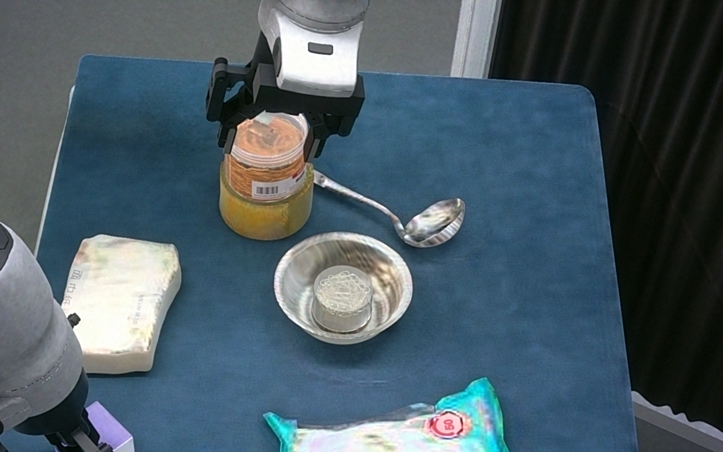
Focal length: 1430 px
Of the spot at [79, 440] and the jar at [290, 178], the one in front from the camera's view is the spot at [79, 440].
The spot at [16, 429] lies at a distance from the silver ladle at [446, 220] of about 54 cm.
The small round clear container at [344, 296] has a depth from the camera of 137 cm.
